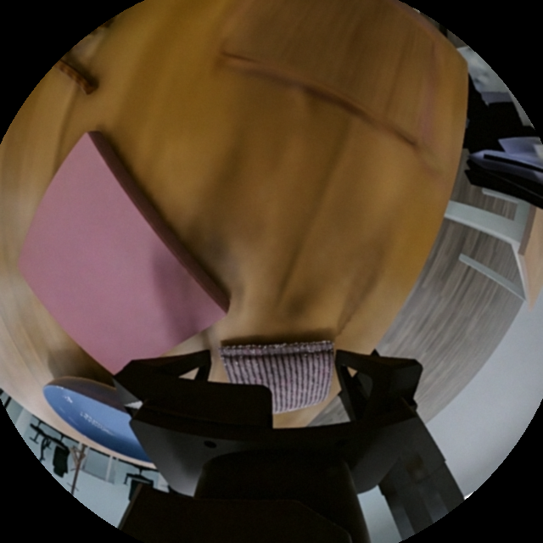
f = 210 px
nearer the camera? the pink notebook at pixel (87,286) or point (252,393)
point (252,393)

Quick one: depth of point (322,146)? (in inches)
4.0 inches

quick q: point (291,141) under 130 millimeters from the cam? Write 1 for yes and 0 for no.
1

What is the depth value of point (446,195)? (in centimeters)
12.4 centimeters

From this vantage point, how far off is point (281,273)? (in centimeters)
13.0 centimeters

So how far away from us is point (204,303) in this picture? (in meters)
0.117 meters

